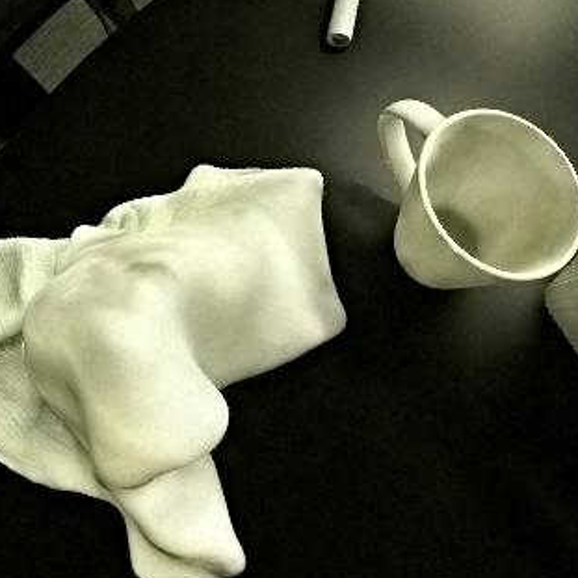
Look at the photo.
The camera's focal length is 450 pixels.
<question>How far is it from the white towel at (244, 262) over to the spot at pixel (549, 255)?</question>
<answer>14.5 centimetres</answer>
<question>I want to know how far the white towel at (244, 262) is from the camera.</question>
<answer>22.1 centimetres</answer>
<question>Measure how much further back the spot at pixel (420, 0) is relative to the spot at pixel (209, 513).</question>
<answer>8.6 centimetres</answer>
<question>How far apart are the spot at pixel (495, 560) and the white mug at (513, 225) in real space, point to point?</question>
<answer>22.9 centimetres</answer>
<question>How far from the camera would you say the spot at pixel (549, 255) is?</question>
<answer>19.0 centimetres</answer>
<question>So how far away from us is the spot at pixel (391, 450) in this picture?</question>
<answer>26.9 centimetres</answer>
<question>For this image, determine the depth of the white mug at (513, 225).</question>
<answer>24.0 centimetres</answer>
